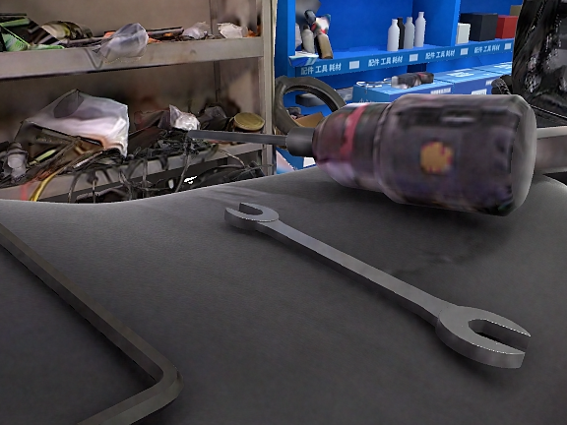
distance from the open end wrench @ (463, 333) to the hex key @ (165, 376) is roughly 0.114 metres
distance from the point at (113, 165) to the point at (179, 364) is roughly 1.859 metres
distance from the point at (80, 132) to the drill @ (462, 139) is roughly 1.821 metres
